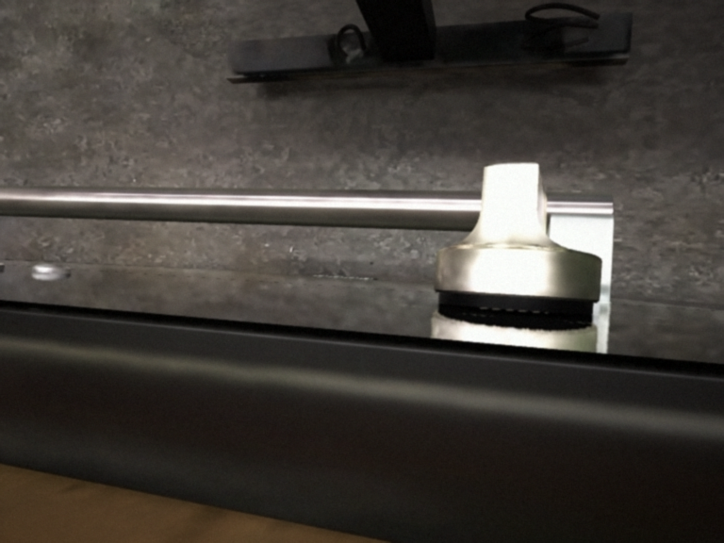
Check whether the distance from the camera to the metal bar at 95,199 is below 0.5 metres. yep
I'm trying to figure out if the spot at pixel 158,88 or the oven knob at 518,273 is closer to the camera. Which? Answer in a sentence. Between the spot at pixel 158,88 and the oven knob at 518,273, the one that comes first in depth is the oven knob at 518,273.
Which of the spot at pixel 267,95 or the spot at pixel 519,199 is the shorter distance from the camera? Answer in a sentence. Between the spot at pixel 267,95 and the spot at pixel 519,199, the lens is nearest to the spot at pixel 519,199.
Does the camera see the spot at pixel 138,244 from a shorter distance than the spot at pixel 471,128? nope
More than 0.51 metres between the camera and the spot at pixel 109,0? yep
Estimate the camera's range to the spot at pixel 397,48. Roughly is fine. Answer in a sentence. In this image, the depth of the spot at pixel 397,48 is roughly 0.68 metres.
